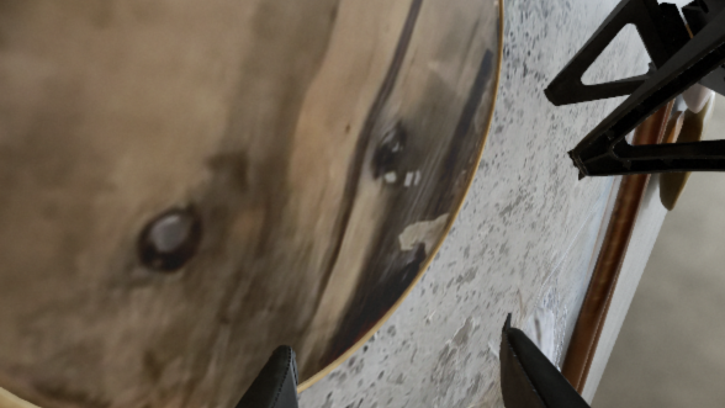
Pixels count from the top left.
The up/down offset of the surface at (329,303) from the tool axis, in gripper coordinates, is 95 millimeters down.
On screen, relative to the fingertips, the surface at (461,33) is higher.
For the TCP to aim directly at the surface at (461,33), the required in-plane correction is 46 millimeters right and 35 millimeters up.
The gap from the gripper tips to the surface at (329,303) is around 145 millimeters.
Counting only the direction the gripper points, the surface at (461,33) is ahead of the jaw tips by 194 millimeters.
